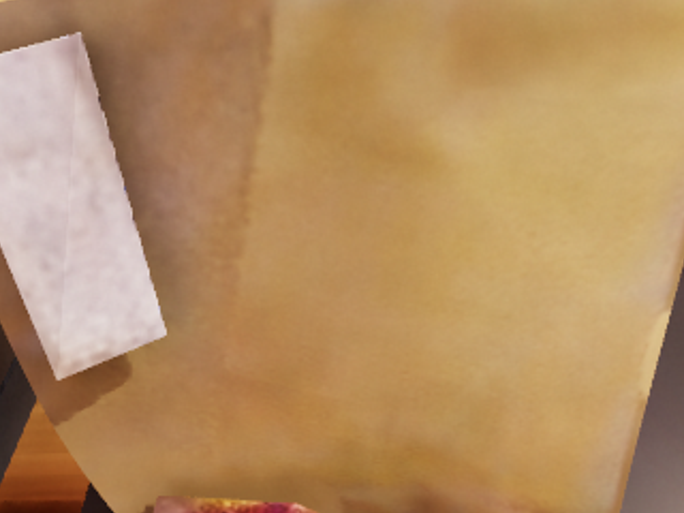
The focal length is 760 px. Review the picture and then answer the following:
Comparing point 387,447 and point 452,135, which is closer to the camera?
point 452,135

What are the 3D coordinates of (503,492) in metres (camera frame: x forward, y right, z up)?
(0.297, 0.062, -0.093)

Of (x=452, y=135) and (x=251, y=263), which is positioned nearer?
(x=452, y=135)

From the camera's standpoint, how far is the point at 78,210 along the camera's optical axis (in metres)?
0.209

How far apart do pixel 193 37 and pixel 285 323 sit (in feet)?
0.330

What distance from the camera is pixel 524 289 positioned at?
0.247m

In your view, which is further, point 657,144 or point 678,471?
point 678,471

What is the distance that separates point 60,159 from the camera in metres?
0.203

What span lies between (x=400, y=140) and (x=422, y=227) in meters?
0.031

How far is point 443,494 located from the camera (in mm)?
315

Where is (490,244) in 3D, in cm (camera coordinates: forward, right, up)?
(23.7, 4.3, 0.3)

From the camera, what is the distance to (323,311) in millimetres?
254

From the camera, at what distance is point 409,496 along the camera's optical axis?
0.328 m

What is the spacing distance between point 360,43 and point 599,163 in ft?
0.243

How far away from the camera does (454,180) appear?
0.224 m

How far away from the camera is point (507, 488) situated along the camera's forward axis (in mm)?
295

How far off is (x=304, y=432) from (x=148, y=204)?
120 millimetres
